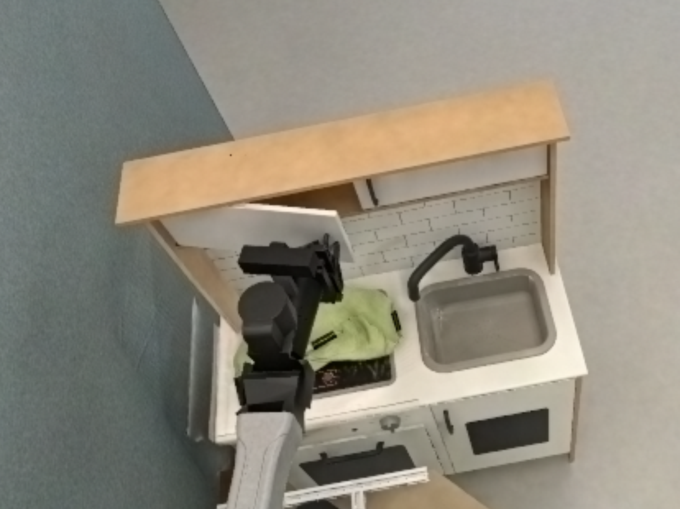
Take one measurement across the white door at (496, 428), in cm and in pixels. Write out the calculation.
Physical size: about 25.6 cm
Opposite edges: (443, 438), (573, 414)
Apparent size = sqrt((573 - 443)^2 + (438 - 414)^2) = 132 px
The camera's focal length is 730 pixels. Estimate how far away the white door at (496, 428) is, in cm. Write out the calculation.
Distance from the camera = focal length * physical size / apparent size = 730 * 25.6 / 132 = 141.6 cm
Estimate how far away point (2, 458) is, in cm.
84.7
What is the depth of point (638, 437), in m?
1.71
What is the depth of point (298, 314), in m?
0.90
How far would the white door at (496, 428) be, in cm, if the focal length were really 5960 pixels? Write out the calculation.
Distance from the camera = focal length * physical size / apparent size = 5960 * 25.6 / 132 = 1155.9 cm
